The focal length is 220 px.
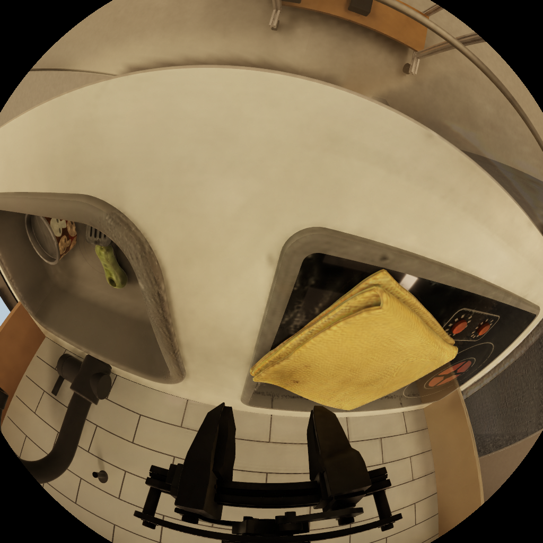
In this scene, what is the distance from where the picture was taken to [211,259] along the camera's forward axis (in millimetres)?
84

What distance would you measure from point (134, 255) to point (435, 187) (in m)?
0.12

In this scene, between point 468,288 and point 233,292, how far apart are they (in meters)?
0.12

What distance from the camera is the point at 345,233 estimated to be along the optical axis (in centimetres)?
7.3

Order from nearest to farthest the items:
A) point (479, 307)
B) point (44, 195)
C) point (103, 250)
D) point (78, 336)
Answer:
point (44, 195)
point (479, 307)
point (103, 250)
point (78, 336)

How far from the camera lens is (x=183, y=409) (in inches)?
7.78

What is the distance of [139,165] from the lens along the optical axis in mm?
61

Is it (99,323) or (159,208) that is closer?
(159,208)

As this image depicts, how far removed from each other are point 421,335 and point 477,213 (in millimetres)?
62

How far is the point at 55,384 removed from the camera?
0.437ft

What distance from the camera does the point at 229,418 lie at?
0.261ft

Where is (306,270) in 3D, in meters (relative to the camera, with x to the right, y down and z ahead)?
(0.013, 0.000, 0.080)

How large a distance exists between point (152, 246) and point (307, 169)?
6.8 cm

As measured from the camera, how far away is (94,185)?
64mm

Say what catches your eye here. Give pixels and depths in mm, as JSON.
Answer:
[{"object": "yellow towel", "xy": [385, 327], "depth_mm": 79}, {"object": "spatula", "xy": [117, 280], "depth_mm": 168}]

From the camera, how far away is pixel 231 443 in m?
0.08

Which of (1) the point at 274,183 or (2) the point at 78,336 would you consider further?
(2) the point at 78,336

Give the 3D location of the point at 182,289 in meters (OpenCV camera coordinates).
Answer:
(-0.042, 0.008, 0.096)
